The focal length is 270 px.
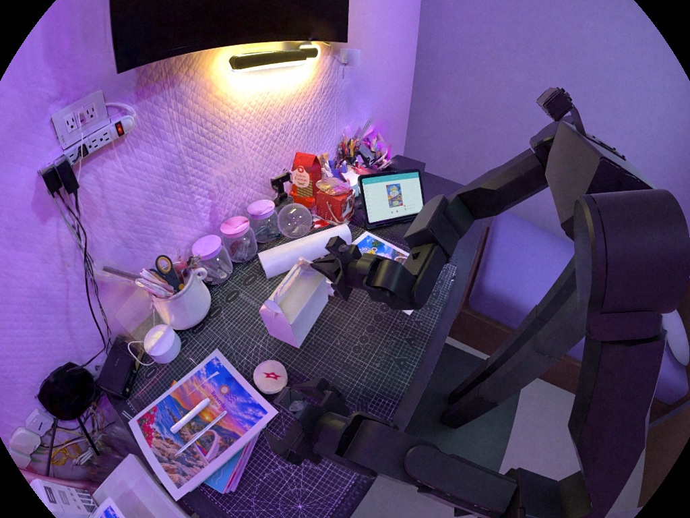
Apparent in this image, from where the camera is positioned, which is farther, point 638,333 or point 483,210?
point 483,210

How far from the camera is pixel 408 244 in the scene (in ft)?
2.02

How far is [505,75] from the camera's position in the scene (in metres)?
1.16

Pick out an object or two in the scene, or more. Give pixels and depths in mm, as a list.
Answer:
- white gable box [301,300]: 543 mm
- jar [241,249]: 771 mm
- tablet [383,199]: 938 mm
- black box [118,356]: 491 mm
- clear ball [300,220]: 836 mm

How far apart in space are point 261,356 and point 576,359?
5.175 ft

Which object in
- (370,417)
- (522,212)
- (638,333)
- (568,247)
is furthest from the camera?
(522,212)

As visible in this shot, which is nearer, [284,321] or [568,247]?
[284,321]

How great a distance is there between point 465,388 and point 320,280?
0.68 meters

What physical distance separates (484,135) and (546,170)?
1393mm

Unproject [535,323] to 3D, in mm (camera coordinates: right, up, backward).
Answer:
(452, -153, -510)

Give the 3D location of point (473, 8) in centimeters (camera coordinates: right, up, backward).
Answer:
(77.9, 152.0, -97.6)

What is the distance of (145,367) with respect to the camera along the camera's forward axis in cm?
51.7

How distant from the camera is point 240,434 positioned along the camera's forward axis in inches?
16.08

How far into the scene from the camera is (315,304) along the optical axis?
59.2cm

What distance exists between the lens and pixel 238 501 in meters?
0.34

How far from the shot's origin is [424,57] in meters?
1.37

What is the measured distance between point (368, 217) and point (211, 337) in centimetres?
63.6

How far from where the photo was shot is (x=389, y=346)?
2.031 ft
